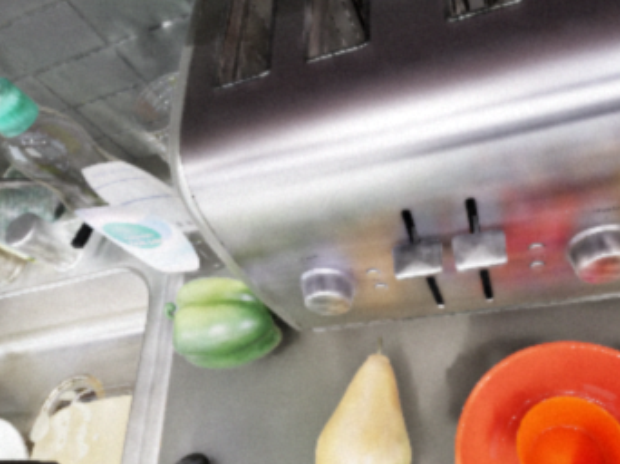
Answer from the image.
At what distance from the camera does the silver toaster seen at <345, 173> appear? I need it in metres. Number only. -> 0.234
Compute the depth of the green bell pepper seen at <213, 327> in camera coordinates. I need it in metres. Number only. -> 0.361
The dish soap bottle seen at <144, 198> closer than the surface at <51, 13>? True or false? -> True.
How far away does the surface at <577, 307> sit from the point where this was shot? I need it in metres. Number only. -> 0.317
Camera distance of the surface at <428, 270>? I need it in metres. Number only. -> 0.240
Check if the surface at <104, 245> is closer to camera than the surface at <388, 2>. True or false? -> False.
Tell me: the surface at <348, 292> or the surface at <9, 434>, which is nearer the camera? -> surface at <348, 292>
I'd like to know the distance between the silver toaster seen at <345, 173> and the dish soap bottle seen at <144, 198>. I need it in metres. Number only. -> 0.212
